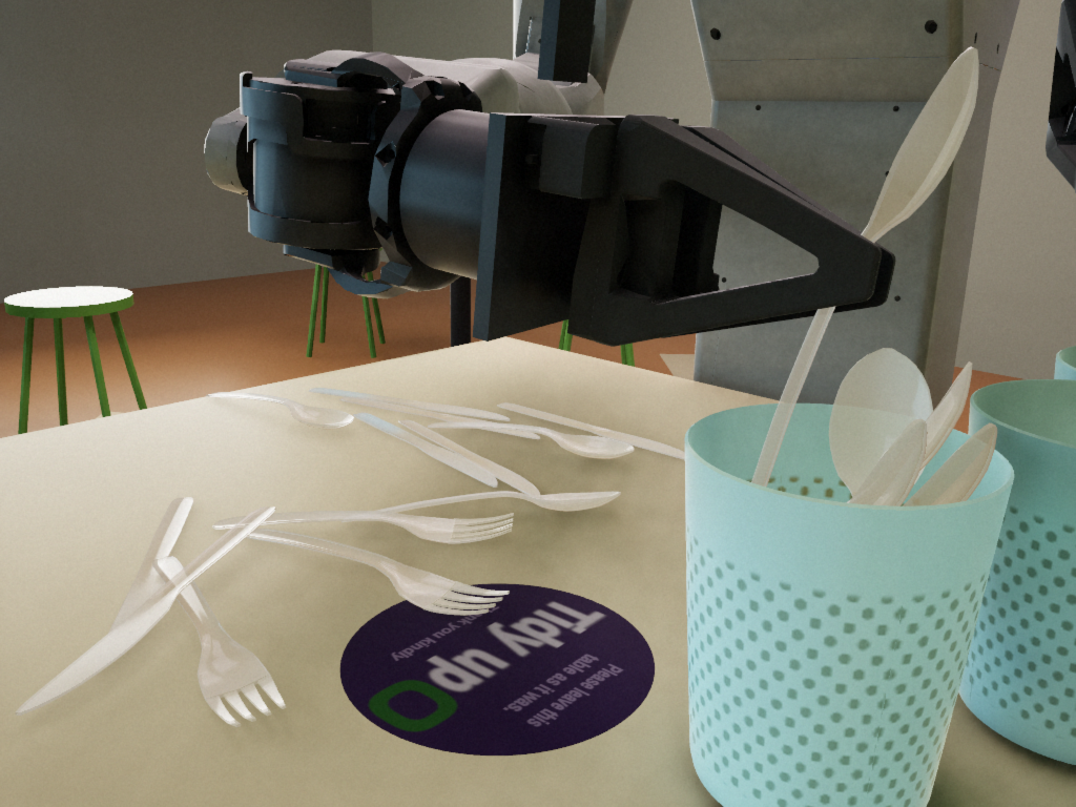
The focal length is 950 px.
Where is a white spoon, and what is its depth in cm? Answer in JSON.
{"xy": [921, 154], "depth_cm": 24.0}
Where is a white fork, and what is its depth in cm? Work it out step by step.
Pixel: (239, 670)
Endpoints: (197, 677), (239, 644)
Span in the image = √((239 − 197)² + (677 − 644)²) = 53 px
True span ≈ 2.0 cm
Depth = focal length × true span / span in the image = 950 × 2.0 / 53 = 35.8 cm
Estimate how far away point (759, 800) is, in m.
0.277
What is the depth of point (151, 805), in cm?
28.9
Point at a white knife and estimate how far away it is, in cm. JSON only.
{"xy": [100, 662], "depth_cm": 34.8}
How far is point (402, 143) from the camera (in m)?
0.320
